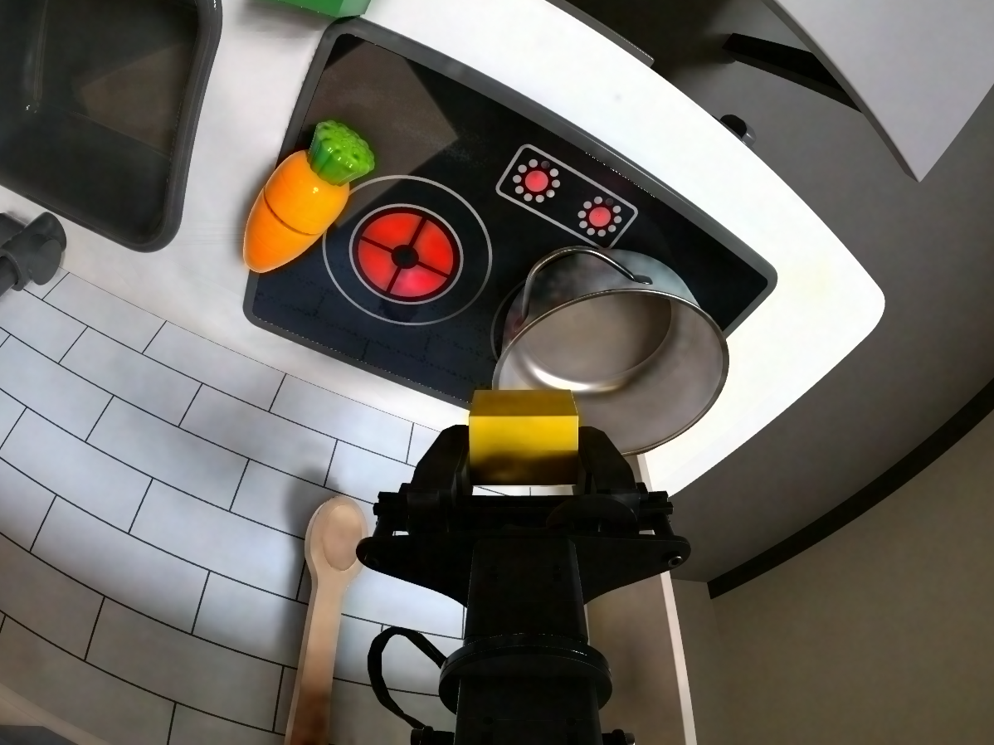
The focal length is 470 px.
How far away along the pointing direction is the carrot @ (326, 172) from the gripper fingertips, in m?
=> around 0.022 m
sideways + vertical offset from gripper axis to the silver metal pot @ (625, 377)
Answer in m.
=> right by 0.067 m, then down by 0.014 m
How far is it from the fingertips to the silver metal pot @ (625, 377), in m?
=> around 0.129 m
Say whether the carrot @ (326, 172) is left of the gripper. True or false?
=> true
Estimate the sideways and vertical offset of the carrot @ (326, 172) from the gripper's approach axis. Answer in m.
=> left by 0.081 m, then up by 0.112 m
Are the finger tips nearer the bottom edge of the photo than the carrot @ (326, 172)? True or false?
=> true
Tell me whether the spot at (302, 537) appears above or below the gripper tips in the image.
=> below
